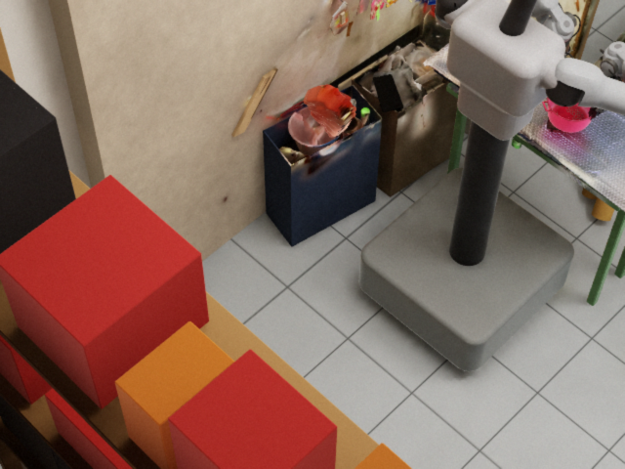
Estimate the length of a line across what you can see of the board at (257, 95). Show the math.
Physical span ≈ 26.7 cm
Endpoints: (236, 136), (272, 69)
Span in pixels = √((272 − 236)² + (136 − 69)²) = 76 px
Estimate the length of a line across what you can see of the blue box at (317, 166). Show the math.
Physical span ≈ 50.9 cm
Endpoints: (265, 195), (380, 132)
Span in pixels = √((380 − 265)² + (195 − 132)²) = 131 px
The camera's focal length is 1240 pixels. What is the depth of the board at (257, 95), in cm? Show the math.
Distance from the camera = focal length × physical span / span in pixels = 1240 × 26.7 / 76 = 435.6 cm
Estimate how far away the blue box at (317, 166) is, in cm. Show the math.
Distance from the camera = focal length × physical span / span in pixels = 1240 × 50.9 / 131 = 481.8 cm
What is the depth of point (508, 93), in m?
3.539
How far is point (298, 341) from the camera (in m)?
4.512
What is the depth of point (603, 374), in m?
4.442
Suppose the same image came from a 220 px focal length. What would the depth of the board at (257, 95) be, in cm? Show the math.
Distance from the camera = focal length × physical span / span in pixels = 220 × 26.7 / 76 = 77.3 cm
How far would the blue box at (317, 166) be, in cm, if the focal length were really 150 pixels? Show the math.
Distance from the camera = focal length × physical span / span in pixels = 150 × 50.9 / 131 = 58.3 cm
